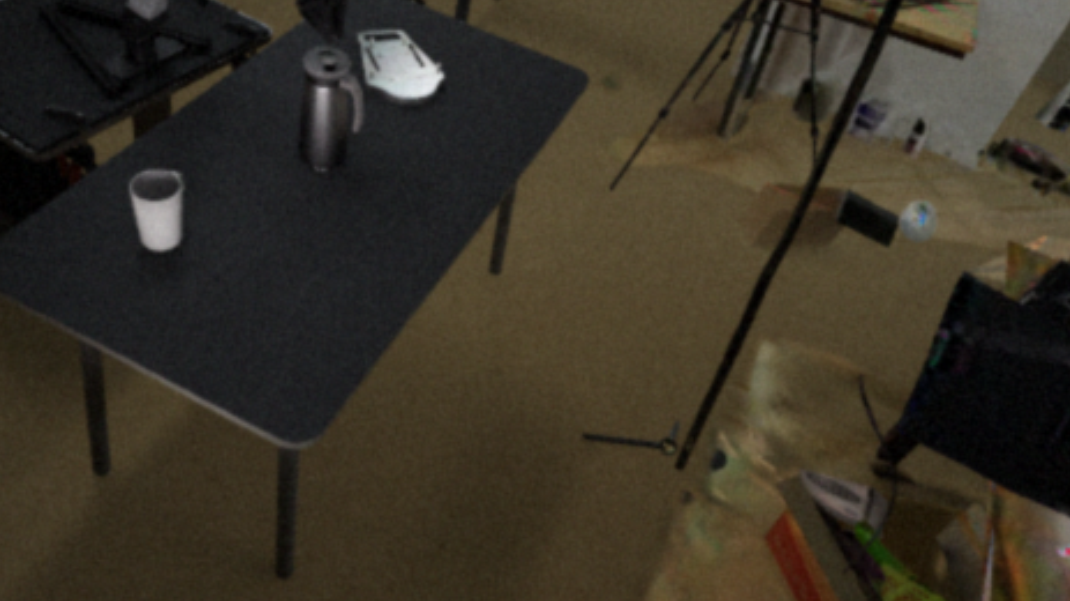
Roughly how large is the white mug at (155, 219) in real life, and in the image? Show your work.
Actual size: about 13.7 cm
Edges: (155, 171), (155, 249)
Size in pixels = 249 - 171 = 78 px
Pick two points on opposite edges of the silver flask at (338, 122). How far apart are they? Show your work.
Actual size: about 11.8 cm
Edges: (300, 118), (360, 125)
Size in pixels = sqrt((360 - 300)^2 + (125 - 118)^2) = 60 px
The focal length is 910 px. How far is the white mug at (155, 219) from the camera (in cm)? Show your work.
Distance from the camera = focal length * actual size / size in pixels = 910 * 13.7 / 78 = 159.8 cm
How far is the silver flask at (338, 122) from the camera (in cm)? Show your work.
Distance from the camera = focal length * actual size / size in pixels = 910 * 11.8 / 60 = 179.0 cm
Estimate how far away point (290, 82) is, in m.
2.06
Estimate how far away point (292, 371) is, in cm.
149.0
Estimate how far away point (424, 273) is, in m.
1.70
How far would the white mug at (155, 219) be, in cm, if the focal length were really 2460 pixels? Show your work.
Distance from the camera = focal length * actual size / size in pixels = 2460 * 13.7 / 78 = 432.1 cm
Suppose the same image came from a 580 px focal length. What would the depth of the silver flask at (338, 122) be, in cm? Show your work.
Distance from the camera = focal length * actual size / size in pixels = 580 * 11.8 / 60 = 114.1 cm
